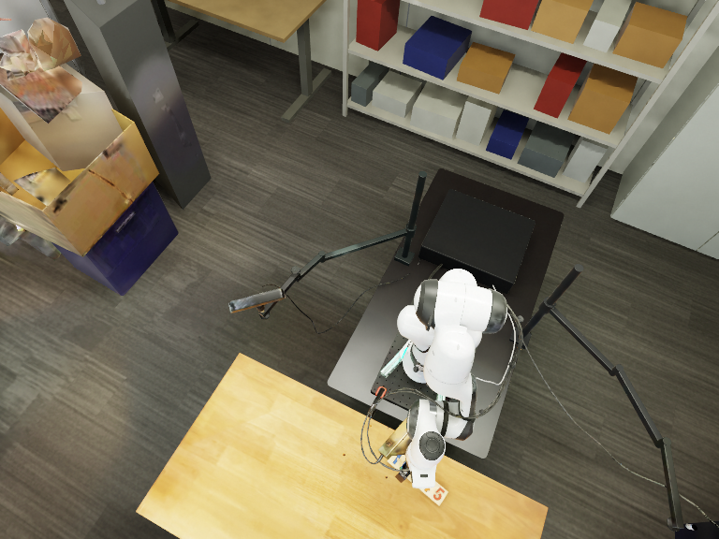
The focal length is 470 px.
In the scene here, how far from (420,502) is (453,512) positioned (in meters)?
0.109

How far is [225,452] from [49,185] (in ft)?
4.701

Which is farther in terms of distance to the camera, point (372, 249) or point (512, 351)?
point (372, 249)

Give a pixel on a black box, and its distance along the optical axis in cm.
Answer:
(452, 239), 198.0 cm

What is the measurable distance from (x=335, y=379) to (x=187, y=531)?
66.9 cm

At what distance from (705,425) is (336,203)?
7.993 feet

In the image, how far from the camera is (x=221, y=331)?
2665 mm

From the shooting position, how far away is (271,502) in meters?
1.541

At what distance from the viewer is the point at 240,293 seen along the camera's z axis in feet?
9.160

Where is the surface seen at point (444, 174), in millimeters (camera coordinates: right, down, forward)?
(408, -458, 2286)

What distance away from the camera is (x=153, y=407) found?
2.439m

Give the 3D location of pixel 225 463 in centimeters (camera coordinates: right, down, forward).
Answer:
(-45.1, 65.3, 159.4)

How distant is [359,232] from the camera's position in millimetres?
3047

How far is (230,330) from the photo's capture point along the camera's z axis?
8.760ft

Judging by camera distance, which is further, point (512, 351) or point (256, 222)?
point (256, 222)

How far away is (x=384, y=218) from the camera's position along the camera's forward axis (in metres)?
3.112

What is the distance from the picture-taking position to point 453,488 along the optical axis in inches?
62.31

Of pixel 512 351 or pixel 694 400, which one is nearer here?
pixel 512 351
